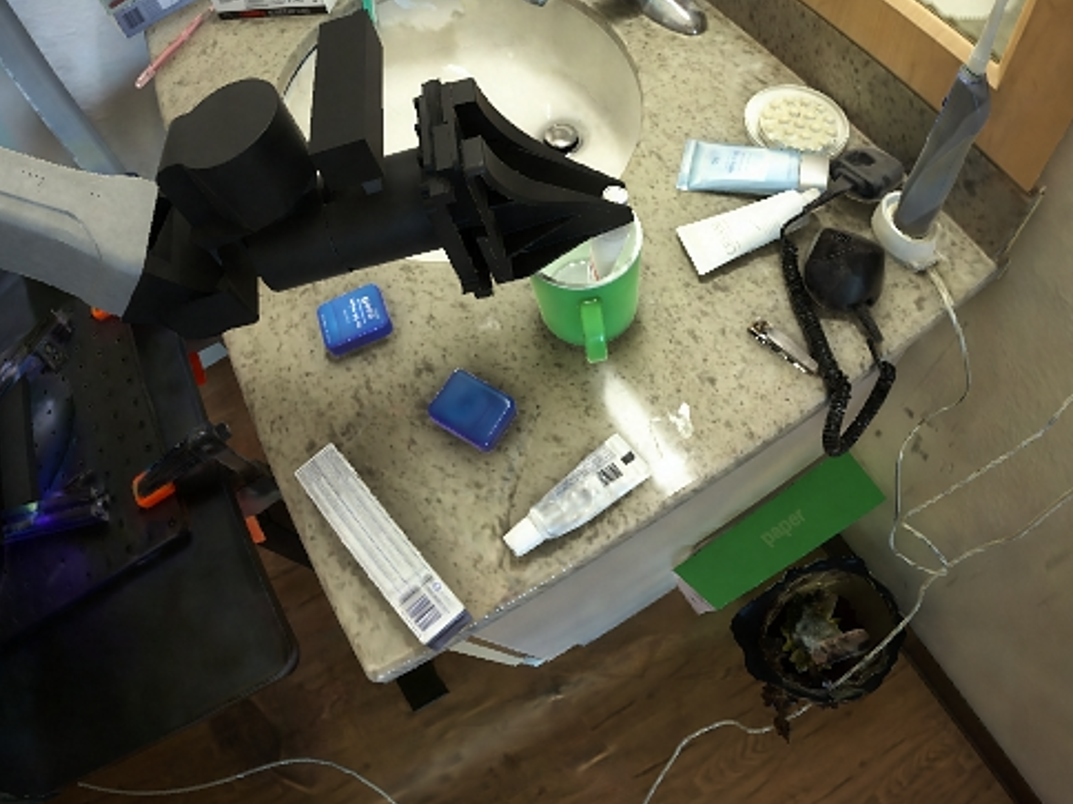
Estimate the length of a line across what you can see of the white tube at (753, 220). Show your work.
Real size ~ 9.6 cm
Endpoints: (688, 252), (802, 197)
Apparent size = sqrt((802 - 688)**2 + (252 - 197)**2) = 127 px
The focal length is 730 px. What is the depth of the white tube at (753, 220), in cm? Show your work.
Distance from the camera = focal length * real size / apparent size = 730 * 9.6 / 127 = 55.2 cm
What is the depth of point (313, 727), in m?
1.11
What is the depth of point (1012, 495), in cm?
68.2
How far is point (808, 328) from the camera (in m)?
0.50
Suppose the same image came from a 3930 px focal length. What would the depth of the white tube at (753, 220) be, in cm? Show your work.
Distance from the camera = focal length * real size / apparent size = 3930 * 9.6 / 127 = 297.1 cm
